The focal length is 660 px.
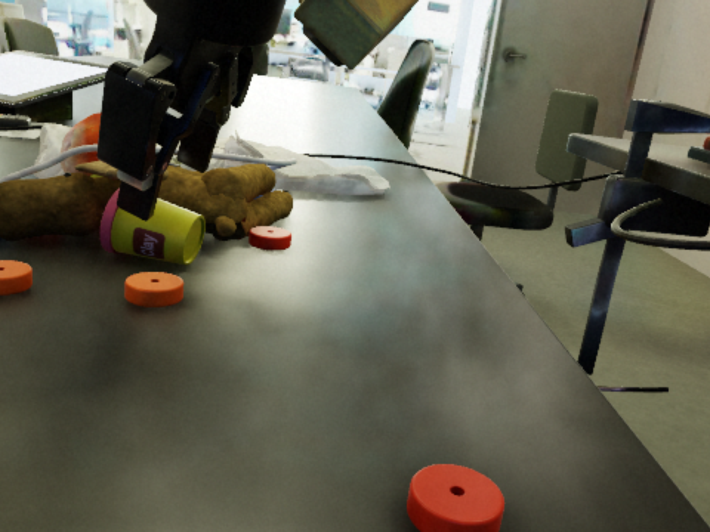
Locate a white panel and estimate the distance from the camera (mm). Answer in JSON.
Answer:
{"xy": [6, 87], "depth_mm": 973}

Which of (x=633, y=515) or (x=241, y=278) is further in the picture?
(x=241, y=278)

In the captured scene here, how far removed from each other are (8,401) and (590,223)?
1.578 ft

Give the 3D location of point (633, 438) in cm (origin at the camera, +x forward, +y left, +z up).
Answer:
(31.0, -13.1, -8.1)

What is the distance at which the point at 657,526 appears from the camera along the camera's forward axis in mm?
249

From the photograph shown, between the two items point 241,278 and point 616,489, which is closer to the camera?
point 616,489

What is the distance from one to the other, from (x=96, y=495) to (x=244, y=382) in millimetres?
99

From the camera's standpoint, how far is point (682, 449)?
5.708ft

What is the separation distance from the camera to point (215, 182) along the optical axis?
498 millimetres

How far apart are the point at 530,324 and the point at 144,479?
27.7 cm

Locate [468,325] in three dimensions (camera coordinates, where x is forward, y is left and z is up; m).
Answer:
(0.421, -0.072, -0.038)

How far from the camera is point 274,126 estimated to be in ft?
4.334

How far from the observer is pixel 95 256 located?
0.465 m

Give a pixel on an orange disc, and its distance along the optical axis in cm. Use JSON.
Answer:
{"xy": [0, 284], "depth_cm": 37.7}

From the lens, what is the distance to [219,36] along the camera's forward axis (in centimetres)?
33.5

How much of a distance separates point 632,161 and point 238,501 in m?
0.478

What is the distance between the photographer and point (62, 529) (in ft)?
0.699

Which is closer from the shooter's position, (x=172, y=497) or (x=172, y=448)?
(x=172, y=497)

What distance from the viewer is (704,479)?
1.617 m
